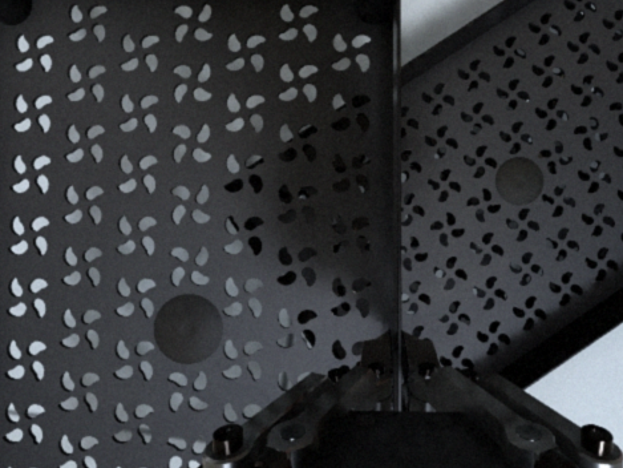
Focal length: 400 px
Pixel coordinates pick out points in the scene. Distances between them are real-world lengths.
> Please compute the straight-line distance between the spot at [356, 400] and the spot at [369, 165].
~12.3 centimetres.
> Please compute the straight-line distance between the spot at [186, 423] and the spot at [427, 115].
~24.0 centimetres.
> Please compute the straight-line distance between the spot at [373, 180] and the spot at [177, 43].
~12.6 centimetres.
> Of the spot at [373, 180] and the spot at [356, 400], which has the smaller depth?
The spot at [356, 400].
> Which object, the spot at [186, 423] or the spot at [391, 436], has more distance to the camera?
The spot at [186, 423].
